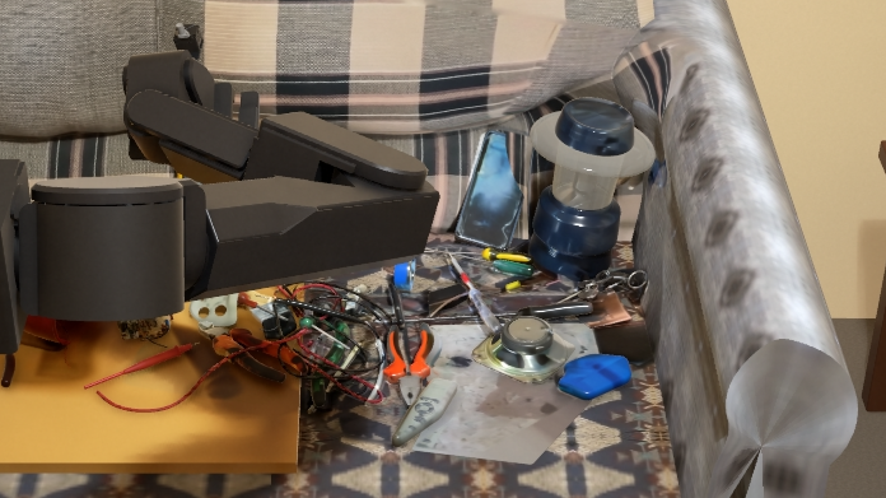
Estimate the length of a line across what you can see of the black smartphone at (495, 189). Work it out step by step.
Real size ≈ 7.4 cm
Edge pixels: (469, 182), (523, 198)
Size in pixels = √((523 − 469)² + (198 − 182)²) = 56 px
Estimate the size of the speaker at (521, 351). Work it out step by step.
Real size ≈ 8.5 cm
Edge pixels: (504, 374), (546, 322)
Size in pixels = √((546 − 504)² + (374 − 322)²) = 67 px
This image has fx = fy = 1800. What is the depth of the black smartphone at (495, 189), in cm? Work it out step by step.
Distance = focal length × real size ÷ size in pixels = 1800 × 7.4 ÷ 56 = 237.9 cm
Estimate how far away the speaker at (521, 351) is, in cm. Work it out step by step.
Distance = focal length × real size ÷ size in pixels = 1800 × 8.5 ÷ 67 = 228.4 cm
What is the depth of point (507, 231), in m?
2.369
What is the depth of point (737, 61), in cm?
229.7
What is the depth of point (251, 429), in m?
2.040
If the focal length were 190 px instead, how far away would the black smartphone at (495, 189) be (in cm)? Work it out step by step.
Distance = focal length × real size ÷ size in pixels = 190 × 7.4 ÷ 56 = 25.1 cm
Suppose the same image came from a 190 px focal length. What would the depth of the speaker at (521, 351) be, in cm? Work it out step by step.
Distance = focal length × real size ÷ size in pixels = 190 × 8.5 ÷ 67 = 24.1 cm
